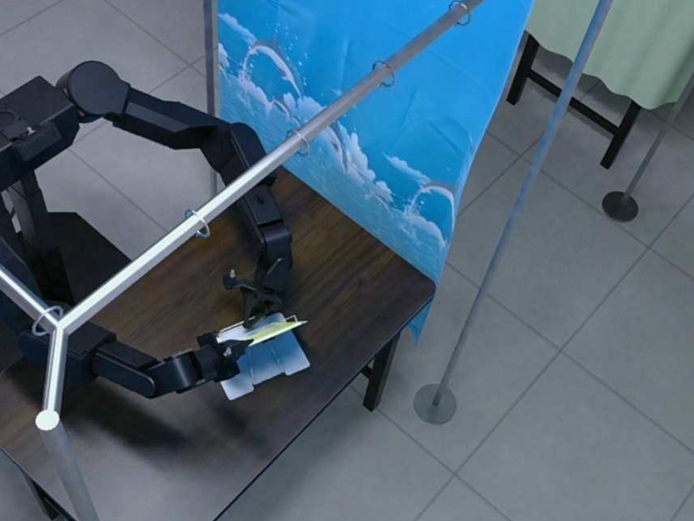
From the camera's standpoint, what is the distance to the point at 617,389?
10.283 ft

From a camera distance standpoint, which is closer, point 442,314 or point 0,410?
point 0,410

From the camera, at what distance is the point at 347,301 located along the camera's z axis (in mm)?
2359

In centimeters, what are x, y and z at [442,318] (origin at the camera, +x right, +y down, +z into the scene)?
(32.6, 19.8, 322.0)

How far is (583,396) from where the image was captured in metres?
3.11

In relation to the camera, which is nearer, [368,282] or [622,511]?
[368,282]

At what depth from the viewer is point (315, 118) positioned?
1181 mm

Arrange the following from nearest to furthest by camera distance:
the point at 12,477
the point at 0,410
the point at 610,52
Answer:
the point at 0,410 < the point at 12,477 < the point at 610,52

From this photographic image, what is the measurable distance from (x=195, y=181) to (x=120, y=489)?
1584 mm

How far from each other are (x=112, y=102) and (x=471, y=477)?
5.235 ft

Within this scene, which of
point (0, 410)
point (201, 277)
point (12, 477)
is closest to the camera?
point (0, 410)

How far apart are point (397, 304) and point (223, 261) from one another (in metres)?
0.45

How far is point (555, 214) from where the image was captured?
138.33 inches

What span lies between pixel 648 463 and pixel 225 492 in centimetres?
155.6

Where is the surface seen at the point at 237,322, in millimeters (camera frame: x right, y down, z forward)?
(-265, 149, 2297)

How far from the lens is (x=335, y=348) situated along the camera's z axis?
2.28 metres

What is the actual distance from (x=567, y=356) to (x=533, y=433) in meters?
0.32

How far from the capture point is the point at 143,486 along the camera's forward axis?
6.751 feet

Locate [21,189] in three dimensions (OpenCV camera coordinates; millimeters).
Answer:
(-773, -169, 2281)

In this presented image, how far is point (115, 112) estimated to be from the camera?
2081 mm

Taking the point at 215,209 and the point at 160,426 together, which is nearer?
the point at 215,209

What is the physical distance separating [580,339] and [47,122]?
6.545ft

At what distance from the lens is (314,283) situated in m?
2.38
